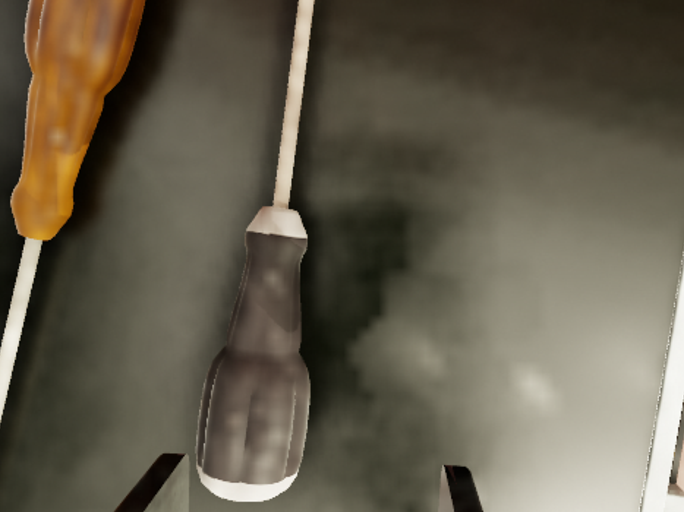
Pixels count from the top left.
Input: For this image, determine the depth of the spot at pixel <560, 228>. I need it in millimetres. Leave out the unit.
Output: 205
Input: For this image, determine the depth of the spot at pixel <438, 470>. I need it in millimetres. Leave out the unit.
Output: 217
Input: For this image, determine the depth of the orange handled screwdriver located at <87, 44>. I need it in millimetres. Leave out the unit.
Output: 184
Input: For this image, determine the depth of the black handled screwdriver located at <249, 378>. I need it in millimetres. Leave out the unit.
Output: 186
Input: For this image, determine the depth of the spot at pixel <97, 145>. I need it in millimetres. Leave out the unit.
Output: 213
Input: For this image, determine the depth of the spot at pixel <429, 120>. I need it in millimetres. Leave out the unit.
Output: 204
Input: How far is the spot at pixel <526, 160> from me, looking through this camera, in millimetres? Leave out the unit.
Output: 204
